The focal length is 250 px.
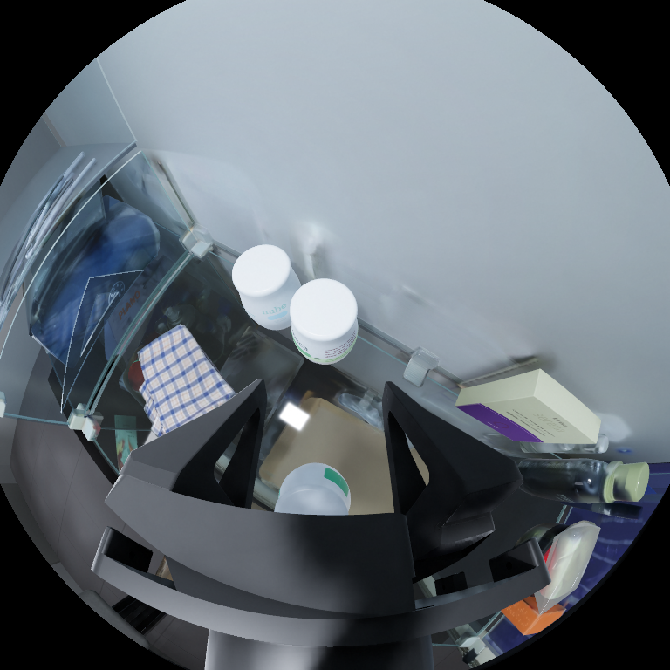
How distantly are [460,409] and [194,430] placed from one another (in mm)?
237

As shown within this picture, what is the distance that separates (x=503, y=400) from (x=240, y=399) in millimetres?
171

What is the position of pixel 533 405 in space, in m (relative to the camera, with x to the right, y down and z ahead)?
(0.132, 0.047, 0.127)

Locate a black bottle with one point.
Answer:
(564, 479)

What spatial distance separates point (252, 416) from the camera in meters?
0.108

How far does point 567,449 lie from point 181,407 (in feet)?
1.249

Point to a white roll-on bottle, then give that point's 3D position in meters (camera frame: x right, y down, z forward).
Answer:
(324,303), at (-0.007, -0.021, 0.167)

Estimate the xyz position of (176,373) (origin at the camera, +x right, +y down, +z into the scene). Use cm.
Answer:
(-16.3, 4.0, 22.3)

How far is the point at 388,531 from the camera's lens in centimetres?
3.7

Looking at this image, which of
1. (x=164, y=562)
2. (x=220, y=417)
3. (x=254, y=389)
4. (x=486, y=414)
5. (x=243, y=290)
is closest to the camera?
(x=220, y=417)

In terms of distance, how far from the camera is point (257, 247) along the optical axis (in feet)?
0.596

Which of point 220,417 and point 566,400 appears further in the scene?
point 566,400

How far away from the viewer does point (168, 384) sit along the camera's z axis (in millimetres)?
220

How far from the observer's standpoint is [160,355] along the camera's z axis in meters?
0.225

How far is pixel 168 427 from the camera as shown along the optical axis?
0.675 ft

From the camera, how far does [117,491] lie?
0.116 feet

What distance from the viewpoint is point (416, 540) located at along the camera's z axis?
0.208ft

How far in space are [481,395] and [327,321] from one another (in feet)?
0.472

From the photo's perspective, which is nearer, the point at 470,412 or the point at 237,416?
the point at 237,416
